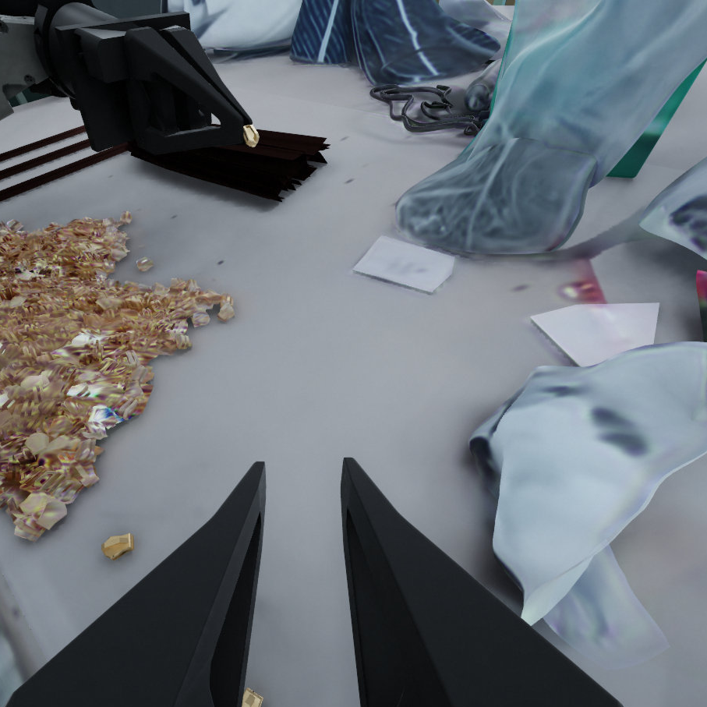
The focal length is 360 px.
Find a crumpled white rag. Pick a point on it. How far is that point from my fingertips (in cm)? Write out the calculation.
Where the fingertips would meet: pixel (303, 477), depth: about 11.4 cm
Crumpled white rag: pixel (607, 461), depth: about 13.2 cm
Forward = object depth - fingertip depth = 13.2 - 11.4 = 1.8 cm
Right of the fingertips: about 11.2 cm
Down from the fingertips: about 0.0 cm
Distance = sqrt(forward^2 + right^2 + down^2) = sqrt(1.8^2 + 11.2^2 + 0.0^2) = 11.3 cm
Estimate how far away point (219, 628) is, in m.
0.060
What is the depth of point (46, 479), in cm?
18.5
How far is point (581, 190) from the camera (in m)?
0.229
